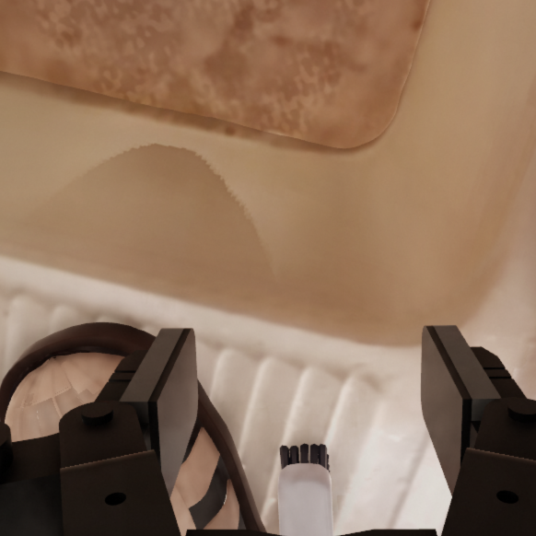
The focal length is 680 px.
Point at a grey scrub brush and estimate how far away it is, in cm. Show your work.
Location: (295, 478)
Opposite edges: (278, 492), (331, 490)
Span in pixels = sqrt((331 - 278)^2 + (492 - 490)^2) = 53 px
Actual span: about 2.5 cm
Distance from the camera = focal length * actual span / span in pixels = 680 * 2.5 / 53 = 32.1 cm
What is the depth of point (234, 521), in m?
0.329
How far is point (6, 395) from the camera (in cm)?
32.2
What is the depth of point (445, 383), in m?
0.129
